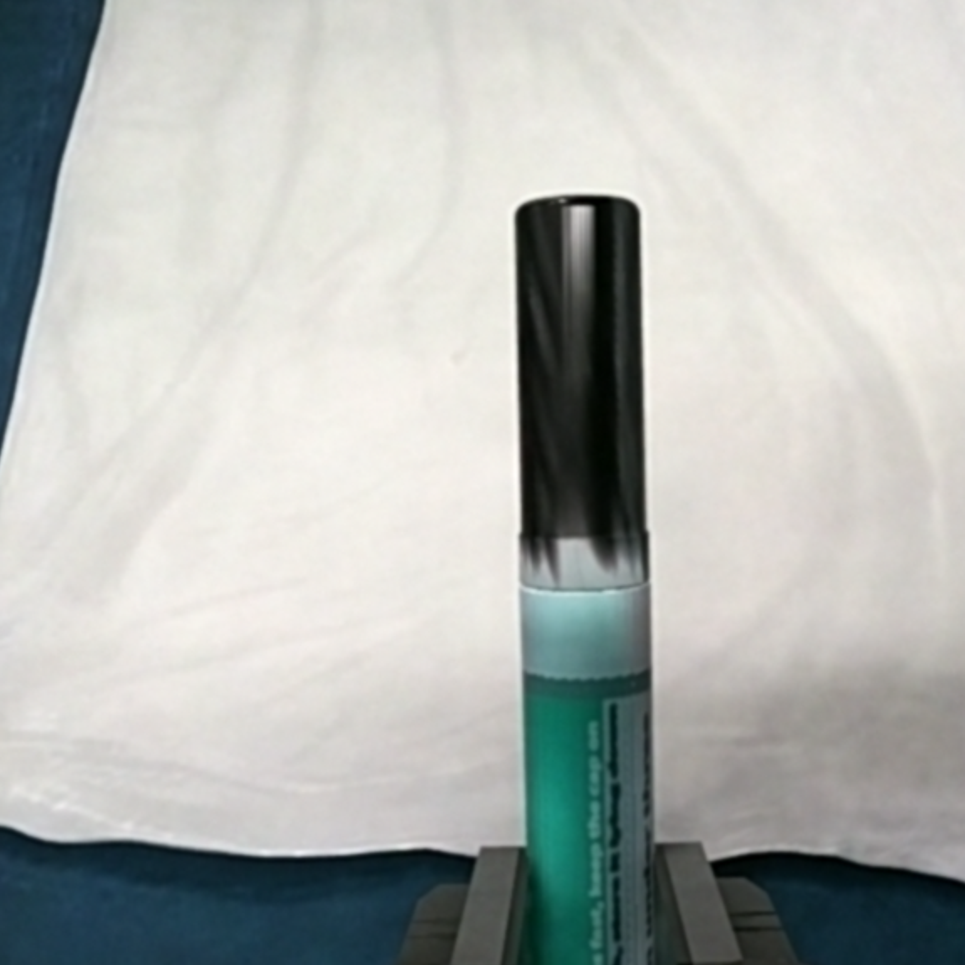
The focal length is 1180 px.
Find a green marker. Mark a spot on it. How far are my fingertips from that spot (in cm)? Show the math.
Where the fingertips would meet: at (593, 939), depth ≈ 14.8 cm
Green marker: at (591, 688), depth ≈ 13.8 cm
Ahead = object depth - fingertip depth = 13.8 - 14.8 = -1.0 cm
Right of the fingertips ≈ -0.1 cm
Down from the fingertips ≈ -3.2 cm
Distance = sqrt(ahead^2 + right^2 + down^2) = sqrt((-1.0)^2 + (-0.1)^2 + (-3.2)^2) = 3.4 cm
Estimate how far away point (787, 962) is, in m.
0.115
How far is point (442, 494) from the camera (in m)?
0.364
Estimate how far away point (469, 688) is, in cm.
33.5
